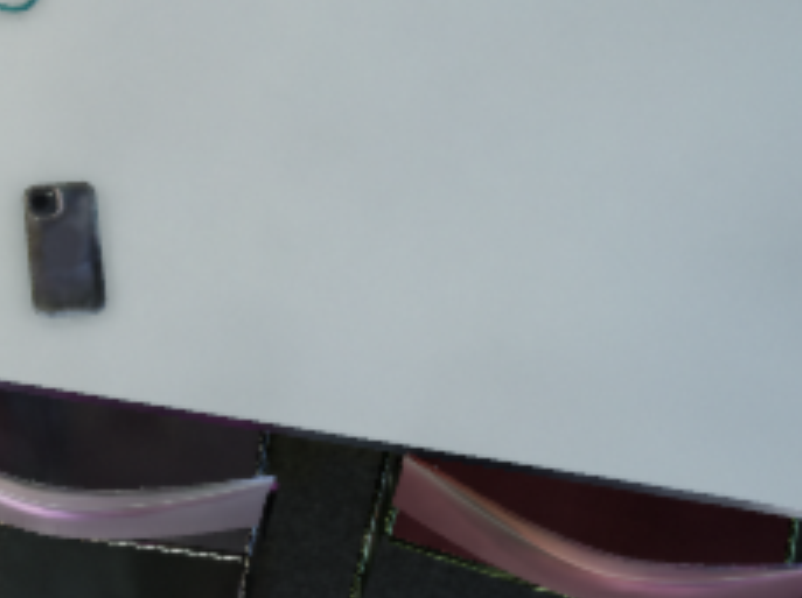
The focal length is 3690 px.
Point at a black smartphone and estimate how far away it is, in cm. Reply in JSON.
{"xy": [64, 222], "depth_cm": 403.7}
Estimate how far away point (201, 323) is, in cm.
400.0
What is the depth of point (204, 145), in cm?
408.8
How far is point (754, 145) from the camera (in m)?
4.096
